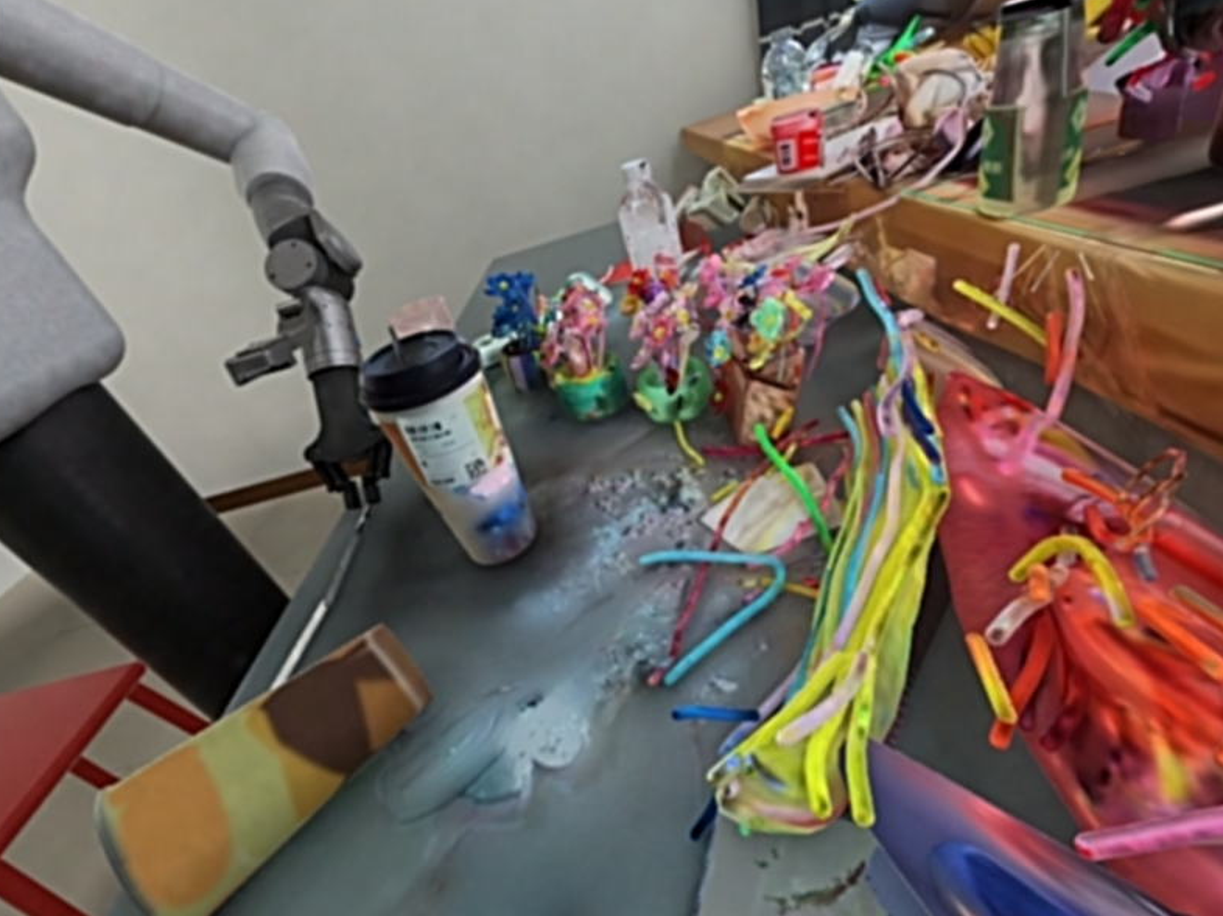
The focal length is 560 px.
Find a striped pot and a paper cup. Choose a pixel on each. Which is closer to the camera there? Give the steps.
Striped pot: at (526, 370), depth ≈ 70.5 cm
Paper cup: at (190, 867), depth ≈ 26.6 cm
Compare the depths: 26.6 < 70.5
Answer: paper cup
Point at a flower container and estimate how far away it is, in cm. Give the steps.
Pixel: (747, 321)
Edge pixels: (704, 353), (801, 345)
Span in pixels = √((801 − 704)² + (353 − 345)²) = 97 px
Real span ≈ 7.8 cm
Distance from the camera = focal length × real span ÷ span in pixels = 560 × 7.8 ÷ 97 = 45.0 cm
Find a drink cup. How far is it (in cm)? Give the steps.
Pixel: (467, 462)
Edge pixels: (424, 492), (511, 458)
Span in pixels = √((511 − 424)² + (492 − 458)²) = 93 px
Real span ≈ 6.9 cm
Distance from the camera = focal length × real span ÷ span in pixels = 560 × 6.9 ÷ 93 = 41.5 cm
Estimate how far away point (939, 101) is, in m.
0.54
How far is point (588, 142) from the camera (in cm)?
176.3
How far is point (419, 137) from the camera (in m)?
1.74
